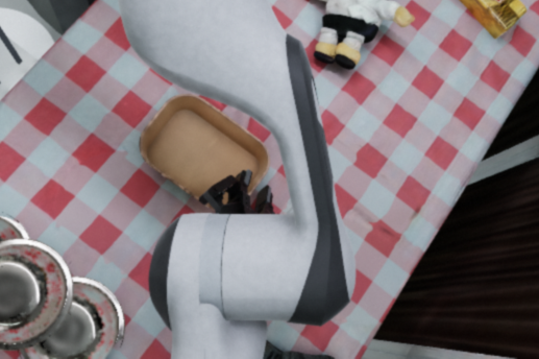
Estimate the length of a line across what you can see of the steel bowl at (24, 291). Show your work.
Real size ≈ 13.3 cm
Edges: (22, 237), (22, 349)
Size in pixels = 349 - 237 = 112 px
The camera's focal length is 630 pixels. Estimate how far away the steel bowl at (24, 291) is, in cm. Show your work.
Distance = focal length * real size / size in pixels = 630 * 13.3 / 112 = 74.8 cm
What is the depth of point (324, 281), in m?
0.522
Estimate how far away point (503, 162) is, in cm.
136.6
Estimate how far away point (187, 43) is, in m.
0.441
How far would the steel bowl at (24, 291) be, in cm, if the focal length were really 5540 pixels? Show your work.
Distance = focal length * real size / size in pixels = 5540 * 13.3 / 112 = 657.9 cm
